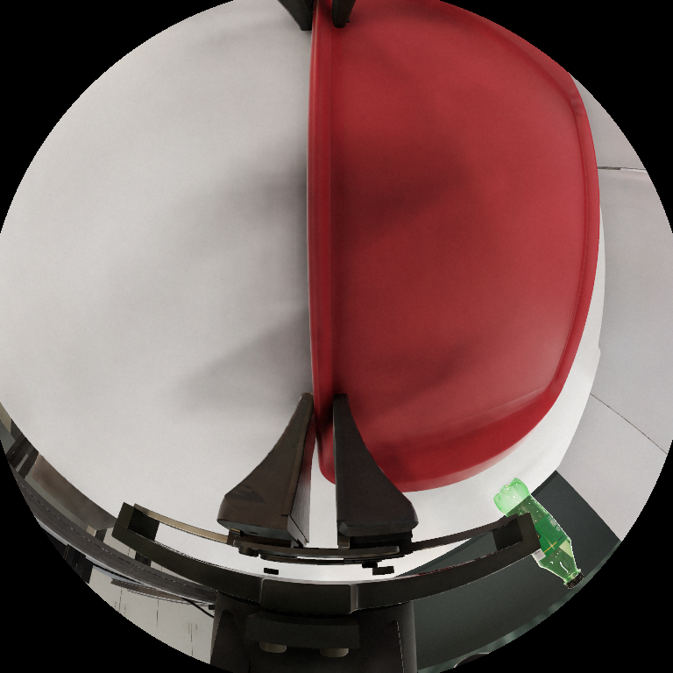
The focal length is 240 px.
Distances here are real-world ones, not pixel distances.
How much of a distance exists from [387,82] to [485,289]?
12.1 centimetres

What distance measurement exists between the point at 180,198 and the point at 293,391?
106 mm

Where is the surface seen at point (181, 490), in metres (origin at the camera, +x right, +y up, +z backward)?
(-0.121, -0.121, -0.136)

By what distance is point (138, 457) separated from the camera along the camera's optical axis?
0.383 ft

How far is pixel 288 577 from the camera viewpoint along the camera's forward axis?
272 millimetres

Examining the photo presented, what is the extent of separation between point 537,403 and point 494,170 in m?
0.216

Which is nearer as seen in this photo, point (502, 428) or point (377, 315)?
point (377, 315)

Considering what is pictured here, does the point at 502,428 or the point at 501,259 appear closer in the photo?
the point at 501,259

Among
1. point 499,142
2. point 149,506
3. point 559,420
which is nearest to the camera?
point 499,142

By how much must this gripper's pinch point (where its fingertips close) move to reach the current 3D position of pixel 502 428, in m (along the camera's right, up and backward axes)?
(0.150, -0.043, -0.043)

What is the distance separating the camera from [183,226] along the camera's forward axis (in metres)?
0.080

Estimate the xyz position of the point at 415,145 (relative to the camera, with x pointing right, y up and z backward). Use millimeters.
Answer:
(36, 87, -82)

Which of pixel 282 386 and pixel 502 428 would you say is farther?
pixel 502 428

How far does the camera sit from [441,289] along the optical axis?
0.367 feet

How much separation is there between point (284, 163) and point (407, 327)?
0.307ft

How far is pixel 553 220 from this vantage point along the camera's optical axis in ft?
0.366

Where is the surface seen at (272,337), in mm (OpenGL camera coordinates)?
(-29, -1, -108)

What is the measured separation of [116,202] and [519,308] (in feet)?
0.777

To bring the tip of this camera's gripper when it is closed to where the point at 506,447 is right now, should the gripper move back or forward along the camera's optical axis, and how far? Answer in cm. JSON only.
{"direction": "forward", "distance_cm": 3.0}

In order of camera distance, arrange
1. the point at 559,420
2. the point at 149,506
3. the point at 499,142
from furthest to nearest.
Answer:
the point at 559,420
the point at 149,506
the point at 499,142

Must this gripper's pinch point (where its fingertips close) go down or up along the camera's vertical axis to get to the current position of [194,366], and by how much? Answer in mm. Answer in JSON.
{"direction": "up", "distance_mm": 21}

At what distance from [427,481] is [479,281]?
0.133 metres

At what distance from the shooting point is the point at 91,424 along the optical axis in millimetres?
99

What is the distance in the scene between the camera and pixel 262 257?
0.093 metres

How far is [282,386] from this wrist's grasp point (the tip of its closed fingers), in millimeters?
24

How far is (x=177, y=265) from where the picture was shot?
85 mm

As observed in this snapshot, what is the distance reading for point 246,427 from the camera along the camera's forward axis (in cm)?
12.3
